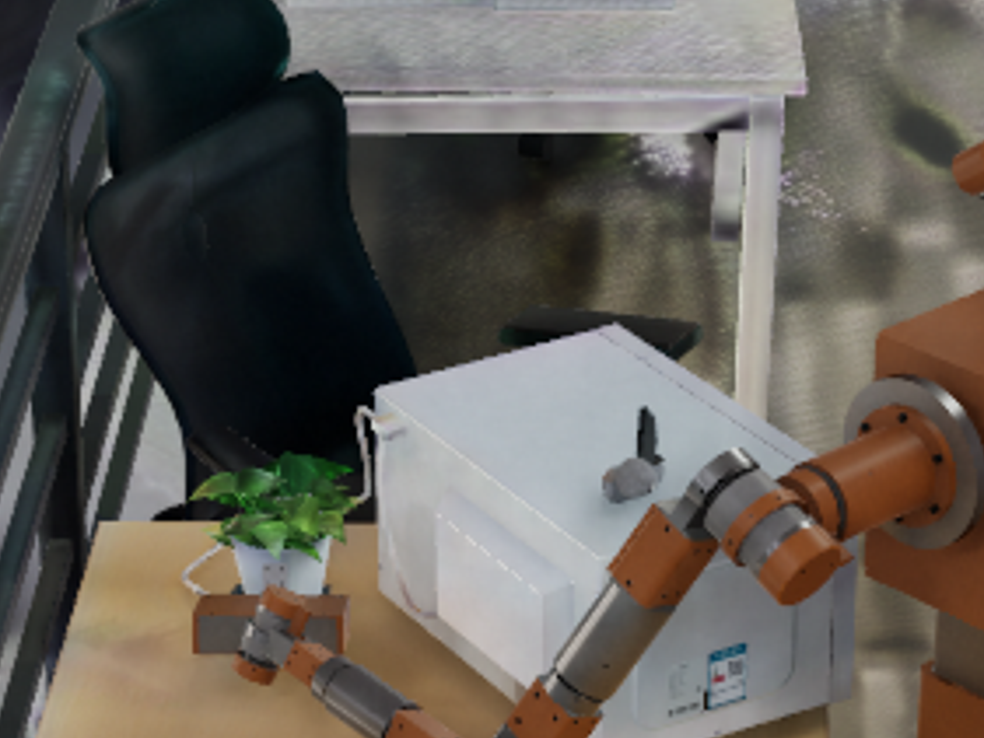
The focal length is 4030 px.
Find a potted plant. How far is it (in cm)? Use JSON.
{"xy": [257, 526], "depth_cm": 426.0}
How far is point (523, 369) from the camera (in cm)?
432.8
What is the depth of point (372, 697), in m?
3.927
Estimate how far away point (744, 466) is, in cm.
364.6
